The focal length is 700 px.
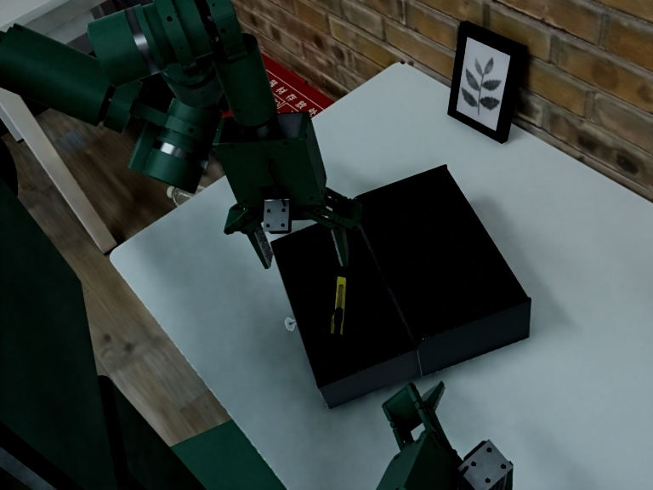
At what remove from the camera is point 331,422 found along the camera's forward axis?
0.84 m

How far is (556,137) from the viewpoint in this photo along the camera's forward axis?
1035 mm

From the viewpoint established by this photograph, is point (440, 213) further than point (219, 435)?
No

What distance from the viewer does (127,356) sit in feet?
6.24

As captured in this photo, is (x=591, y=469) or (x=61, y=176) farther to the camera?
(x=61, y=176)

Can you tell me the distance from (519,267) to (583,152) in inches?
8.42

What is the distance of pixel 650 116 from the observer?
2.888 feet

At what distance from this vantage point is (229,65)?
23.70 inches

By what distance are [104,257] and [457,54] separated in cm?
143.8

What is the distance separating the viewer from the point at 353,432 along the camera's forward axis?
32.44 inches

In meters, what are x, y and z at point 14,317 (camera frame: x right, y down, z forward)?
(-0.249, 0.058, 0.560)

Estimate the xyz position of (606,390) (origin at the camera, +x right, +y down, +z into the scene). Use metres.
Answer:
(0.319, 0.165, 0.798)

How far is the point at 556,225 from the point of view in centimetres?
95.8

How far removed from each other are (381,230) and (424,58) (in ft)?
1.37

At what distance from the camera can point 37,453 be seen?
50.0 centimetres

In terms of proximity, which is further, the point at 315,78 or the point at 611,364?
the point at 315,78

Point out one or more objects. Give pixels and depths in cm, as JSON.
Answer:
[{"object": "yellow utility knife", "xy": [342, 300], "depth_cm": 93.4}, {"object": "black box", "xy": [458, 286], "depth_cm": 84.3}]

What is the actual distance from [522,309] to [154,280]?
53.0 centimetres
